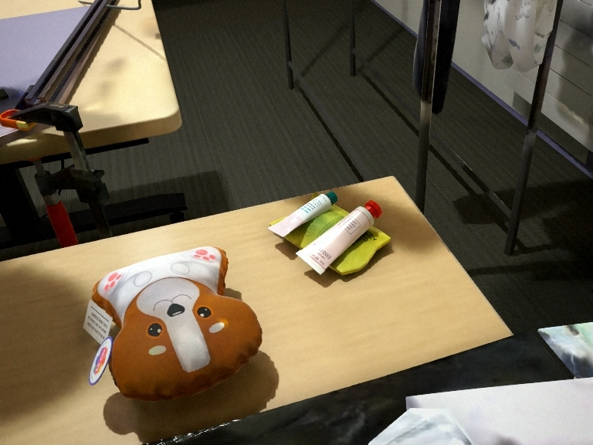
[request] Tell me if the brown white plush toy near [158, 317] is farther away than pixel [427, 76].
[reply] No
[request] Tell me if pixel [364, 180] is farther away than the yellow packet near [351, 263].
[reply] Yes
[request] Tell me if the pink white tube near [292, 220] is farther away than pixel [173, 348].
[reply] Yes
